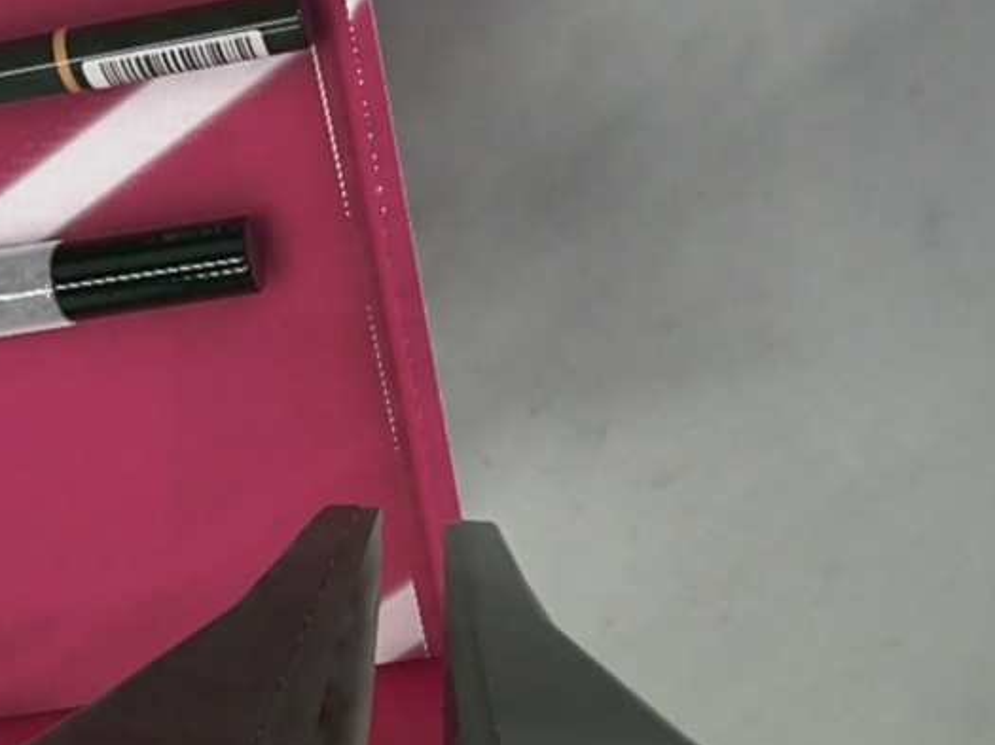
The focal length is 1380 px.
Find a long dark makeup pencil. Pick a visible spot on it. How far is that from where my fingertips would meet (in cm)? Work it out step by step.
Where the fingertips would meet: at (411, 501), depth ≈ 14.1 cm
Long dark makeup pencil: at (91, 54), depth ≈ 22.5 cm
Ahead = object depth - fingertip depth = 22.5 - 14.1 = 8.4 cm
Right of the fingertips ≈ -5.8 cm
Down from the fingertips ≈ -6.1 cm
Distance = √(ahead² + right² + down²) = √(8.4² + (-5.8)² + (-6.1)²) = 11.9 cm
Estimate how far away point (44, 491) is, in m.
0.252
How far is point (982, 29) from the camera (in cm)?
36.2
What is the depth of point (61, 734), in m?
0.082
